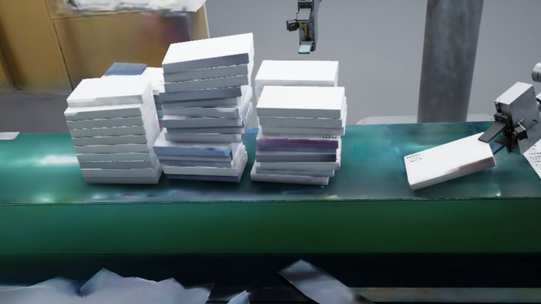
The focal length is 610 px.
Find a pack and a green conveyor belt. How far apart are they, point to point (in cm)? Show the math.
Pack: pixel (459, 160), depth ≈ 141.5 cm
Green conveyor belt: pixel (268, 228), depth ≈ 141.0 cm
Offset in the image plane ≈ 47.3 cm
Depth offset = 141.5 - 141.0 = 0.5 cm
Distance = √(offset in the image plane² + depth offset²) = √(47.3² + 0.5²) = 47.3 cm
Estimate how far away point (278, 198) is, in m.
1.492
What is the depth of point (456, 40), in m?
1.742
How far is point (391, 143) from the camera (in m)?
1.641
